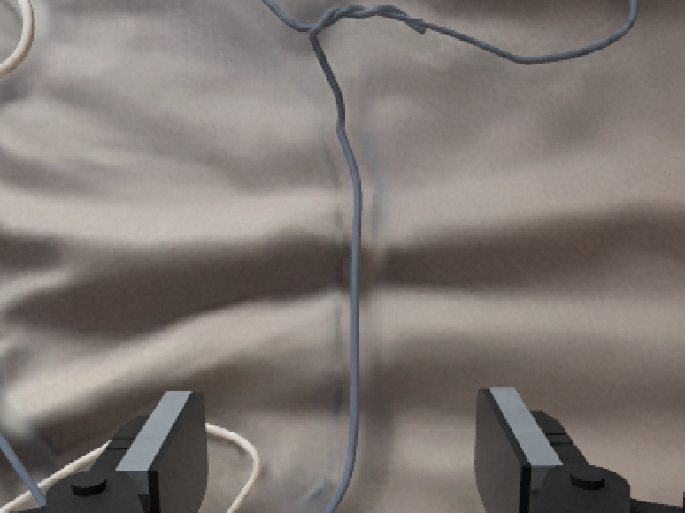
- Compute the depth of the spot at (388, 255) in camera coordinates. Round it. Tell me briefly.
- Around 23 centimeters.
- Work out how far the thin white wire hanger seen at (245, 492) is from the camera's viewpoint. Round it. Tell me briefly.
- Maybe 20 centimeters.
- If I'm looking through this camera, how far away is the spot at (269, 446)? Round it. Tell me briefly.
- Estimated at 22 centimeters.
